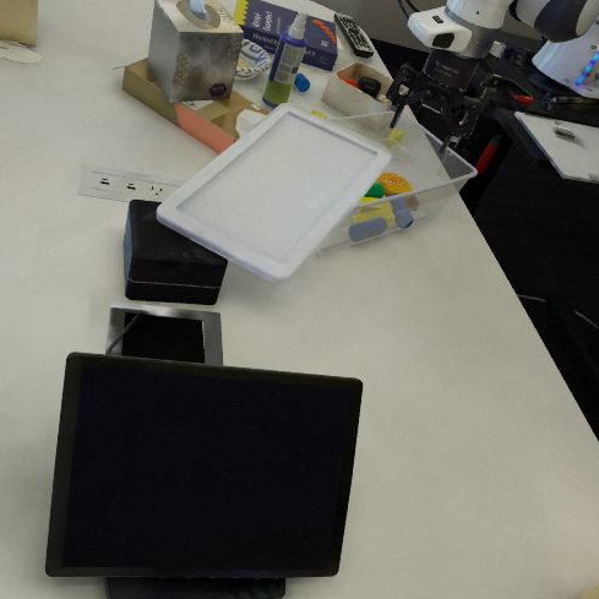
<question>Give me the depth of the black box located at (156,255). Answer in a sentence.</question>
<answer>From where the picture was taken, the black box located at (156,255) is about 826 millimeters away.</answer>
<question>Which is closer to where the photo was taken from, the tablet located at (219,524) or the grey tissue box located at (192,49)? Answer in a sentence.</question>
<answer>Of the tablet located at (219,524) and the grey tissue box located at (192,49), the one in front from the camera's view is the tablet.</answer>
<question>How far is point (65,3) from me, looking through this camera? Answer in a sentence.</question>
<answer>The depth of point (65,3) is 1393 millimeters.</answer>
<question>Estimate the camera's range to point (562,81). Answer in a sentence.</question>
<answer>The camera sees point (562,81) at a depth of 1356 millimeters.</answer>
<question>Find the distance between the brown cardboard box located at (214,132) and the camera. Answer in a sentence.</question>
<answer>Measured from the camera, the brown cardboard box located at (214,132) is 1142 millimeters away.</answer>
<question>From the camera's point of view, is the white rectangular slab located at (576,147) more than 3000 millimeters away?</question>
<answer>No.</answer>
<question>Camera-wise, point (238,544) or the white plastic lid located at (263,175), which is closer? Answer in a sentence.</question>
<answer>Of the white plastic lid located at (263,175) and point (238,544), the one nearer the lens is point (238,544).</answer>
<question>Which lies at the greater depth: point (468,518) or point (54,570)? Answer in a sentence.</question>
<answer>Out of point (468,518) and point (54,570), the one further from the camera is point (468,518).</answer>
